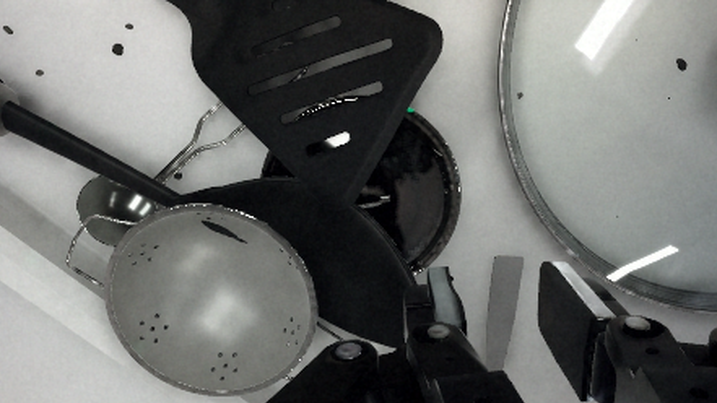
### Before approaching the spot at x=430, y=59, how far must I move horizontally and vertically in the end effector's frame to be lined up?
Left by 1.3 cm, up by 6.5 cm.

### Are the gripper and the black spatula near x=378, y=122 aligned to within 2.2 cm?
Nope.

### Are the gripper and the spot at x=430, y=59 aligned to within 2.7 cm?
Nope.

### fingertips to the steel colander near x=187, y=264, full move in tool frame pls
Left by 12.9 cm, down by 3.5 cm, forward by 11.9 cm.

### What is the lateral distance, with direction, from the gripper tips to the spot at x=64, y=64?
Left by 17.8 cm.

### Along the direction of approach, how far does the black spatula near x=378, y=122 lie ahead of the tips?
About 7.6 cm.

